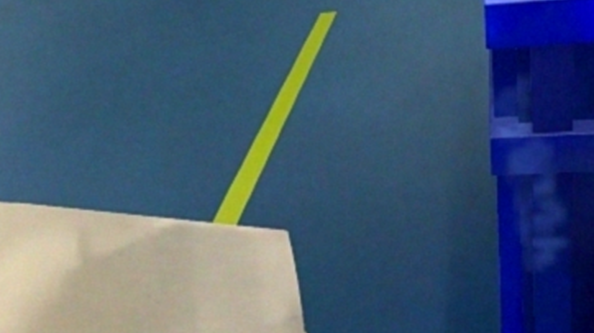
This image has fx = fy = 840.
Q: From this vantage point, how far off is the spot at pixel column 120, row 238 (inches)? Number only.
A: 13.4
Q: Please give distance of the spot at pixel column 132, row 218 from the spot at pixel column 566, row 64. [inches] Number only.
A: 7.3
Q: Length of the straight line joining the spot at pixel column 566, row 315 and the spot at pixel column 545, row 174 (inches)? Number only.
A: 3.0
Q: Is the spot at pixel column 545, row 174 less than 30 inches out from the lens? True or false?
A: true
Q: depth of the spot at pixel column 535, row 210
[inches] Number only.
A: 14.2
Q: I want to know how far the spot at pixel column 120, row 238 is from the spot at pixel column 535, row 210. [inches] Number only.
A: 6.9
